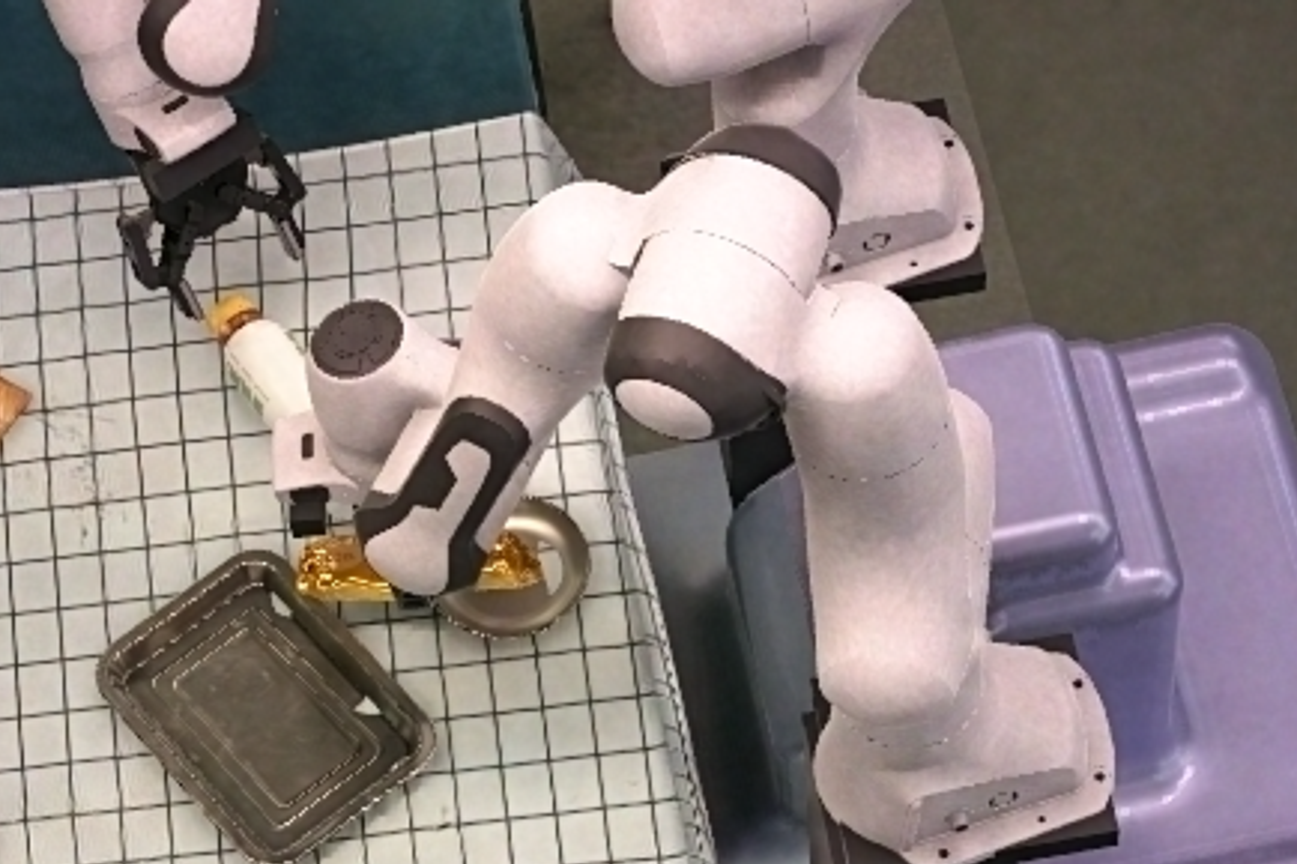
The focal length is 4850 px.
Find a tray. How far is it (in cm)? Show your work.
Location: (204, 707)
Edge pixels: (178, 783), (352, 631)
Span in the image = √((352 - 178)² + (783 - 631)²) = 231 px
Actual span ≈ 18.1 cm
Depth = focal length × actual span / span in the image = 4850 × 18.1 / 231 = 380.0 cm
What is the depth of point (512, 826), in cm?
369.0
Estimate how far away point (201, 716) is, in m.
3.76
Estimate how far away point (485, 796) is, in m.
3.70
